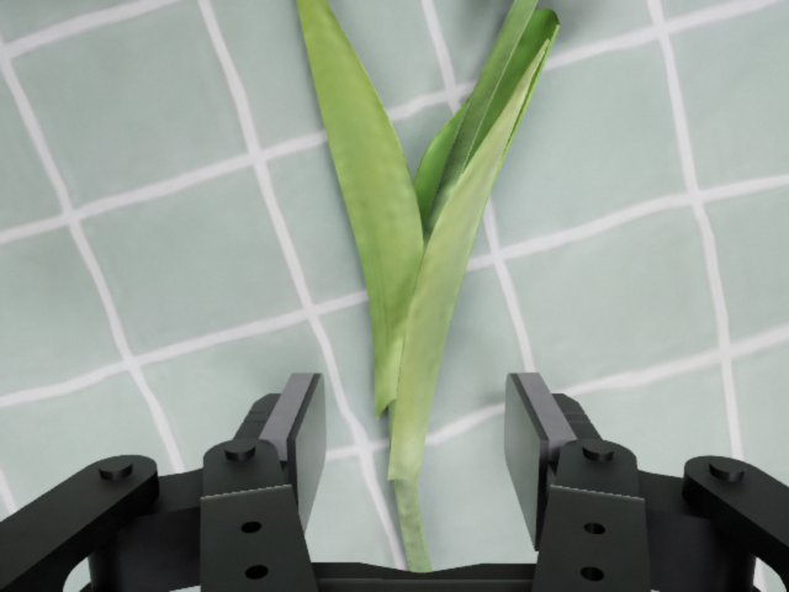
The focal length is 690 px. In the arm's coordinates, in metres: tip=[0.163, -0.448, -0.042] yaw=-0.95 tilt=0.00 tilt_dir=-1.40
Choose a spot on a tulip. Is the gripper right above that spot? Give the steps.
Tulip: pixel (406, 228)
Spot straight below the gripper: (415, 411)
Error right in the picture ≈ -0.002 m
Error up in the picture ≈ 0.043 m
Picture right, in the arm's axes = (cos(yaw), sin(yaw)) = (cos(-0.95), sin(-0.95)) = (0.582, -0.813)
Picture up, in the arm's axes = (-sin(yaw), cos(yaw)) = (0.813, 0.582)
Move = error right · picture right + error up · picture up = -0.002 · (0.582, -0.813) + 0.043 · (0.813, 0.582) = (0.034, 0.027) m
Target = tip + move = (0.163, -0.448) + (0.034, 0.027) = (0.197, -0.421) m
Length of the move = √(0.034² + 0.027²) = 0.043 m
Lined up (within 0.02 m)? 0.043 ≥ 0.02, so no
